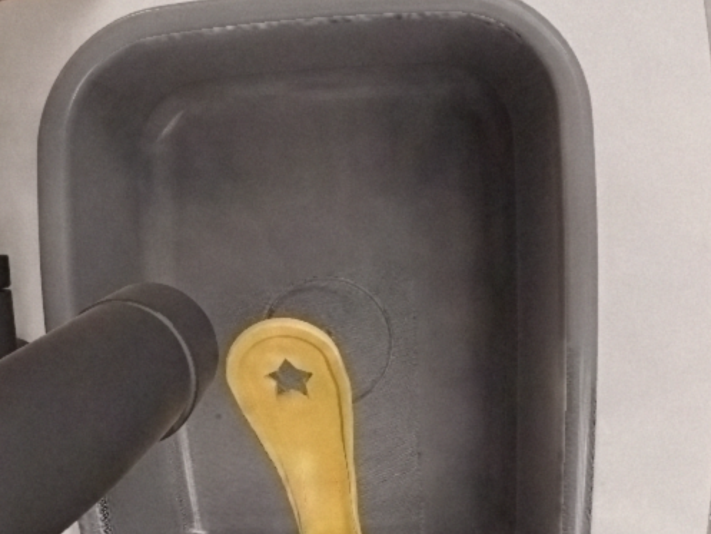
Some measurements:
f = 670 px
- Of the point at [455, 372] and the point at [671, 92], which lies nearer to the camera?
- the point at [671, 92]
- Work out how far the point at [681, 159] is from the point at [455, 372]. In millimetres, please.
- 128 mm
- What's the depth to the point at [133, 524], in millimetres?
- 234 mm
